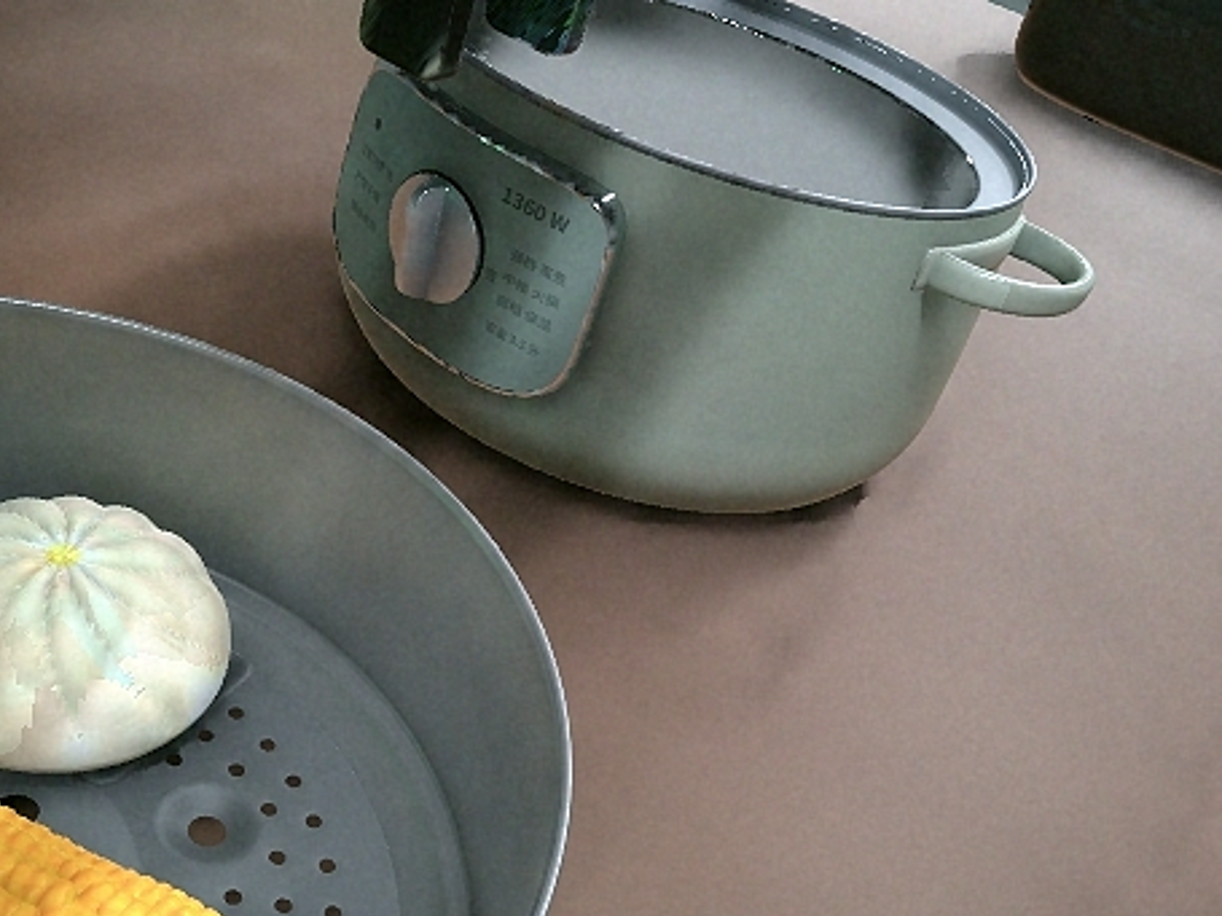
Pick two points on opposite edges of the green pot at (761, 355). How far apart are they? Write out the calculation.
Actual size: about 25.8 cm
Edges: (335, 256), (1081, 256)
Size in pixels = 1081 - 335 = 746 px
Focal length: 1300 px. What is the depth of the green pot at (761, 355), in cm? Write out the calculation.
Distance from the camera = focal length * actual size / size in pixels = 1300 * 25.8 / 746 = 45.0 cm
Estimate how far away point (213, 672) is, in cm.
32.4
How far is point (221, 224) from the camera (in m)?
0.56
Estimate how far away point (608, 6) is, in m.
0.57
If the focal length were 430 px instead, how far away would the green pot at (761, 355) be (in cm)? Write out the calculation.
Distance from the camera = focal length * actual size / size in pixels = 430 * 25.8 / 746 = 14.9 cm
